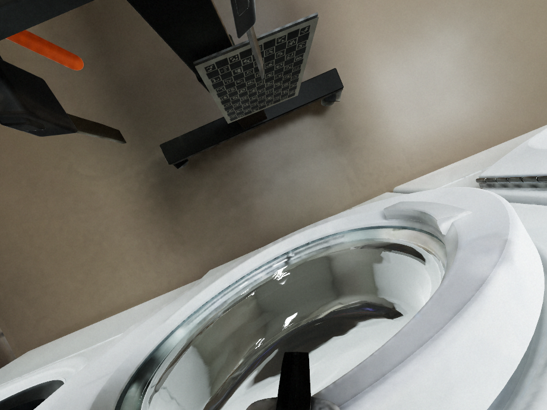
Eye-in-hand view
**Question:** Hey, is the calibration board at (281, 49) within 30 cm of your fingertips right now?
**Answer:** No.

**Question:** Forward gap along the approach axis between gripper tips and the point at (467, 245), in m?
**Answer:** 0.070 m.

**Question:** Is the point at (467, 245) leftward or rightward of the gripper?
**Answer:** Right.

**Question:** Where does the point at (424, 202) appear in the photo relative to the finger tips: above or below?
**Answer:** Above.

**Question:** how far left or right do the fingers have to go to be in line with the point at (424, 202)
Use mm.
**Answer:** 171 mm right.

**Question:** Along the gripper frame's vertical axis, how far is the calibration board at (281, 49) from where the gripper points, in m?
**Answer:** 0.320 m up.

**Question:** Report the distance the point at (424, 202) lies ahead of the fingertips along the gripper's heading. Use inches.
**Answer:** 8.8 in.

